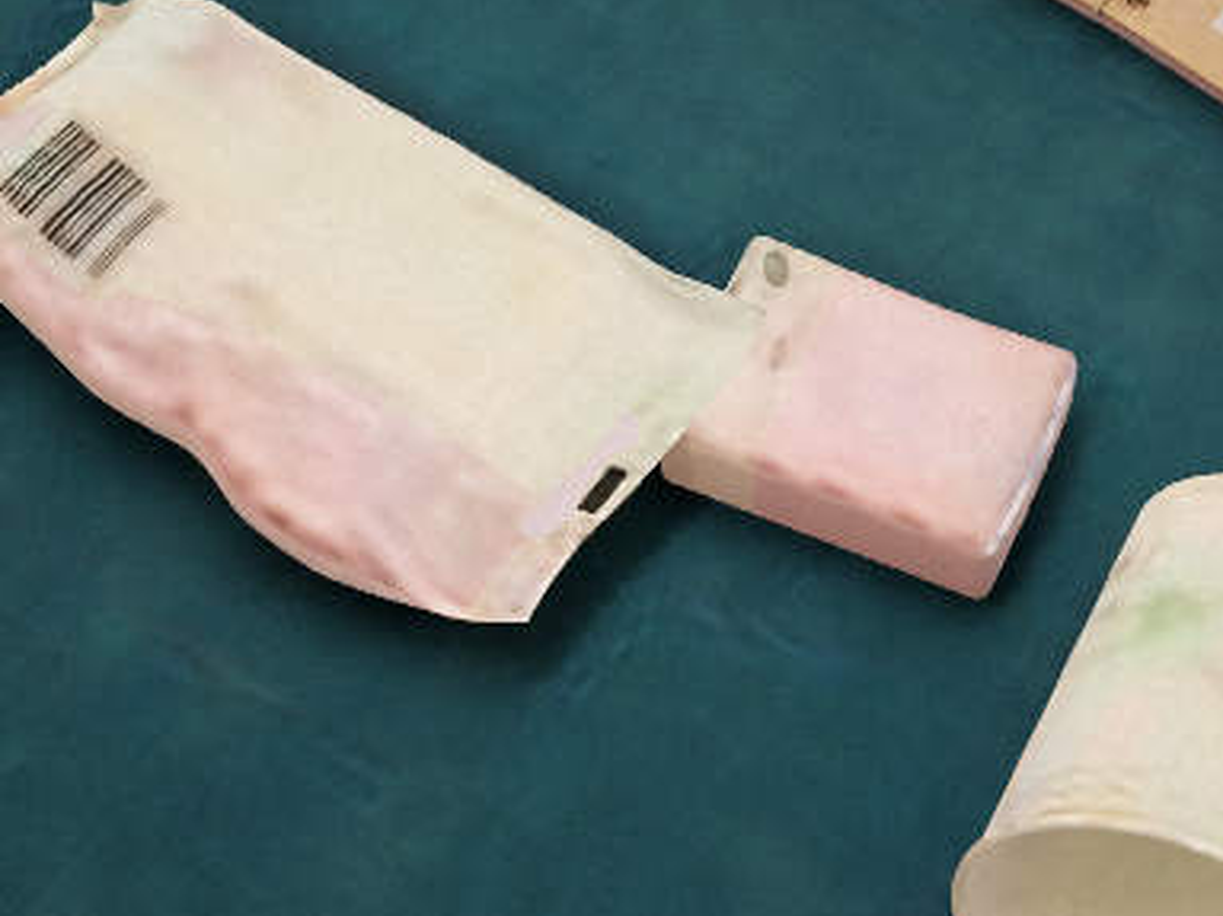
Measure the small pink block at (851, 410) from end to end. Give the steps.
Physical span ~ 6.6 cm
Edges: (738, 367), (1039, 481)
Span in the image = sqrt((1039 - 738)**2 + (481 - 367)**2) = 322 px
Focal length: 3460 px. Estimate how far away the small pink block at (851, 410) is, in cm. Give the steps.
Depth = focal length * physical span / span in the image = 3460 * 6.6 / 322 = 70.9 cm
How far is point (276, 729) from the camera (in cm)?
67.5
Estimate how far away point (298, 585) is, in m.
0.69
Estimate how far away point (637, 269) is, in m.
0.72
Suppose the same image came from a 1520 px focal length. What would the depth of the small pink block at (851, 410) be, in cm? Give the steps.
Depth = focal length * physical span / span in the image = 1520 * 6.6 / 322 = 31.2 cm
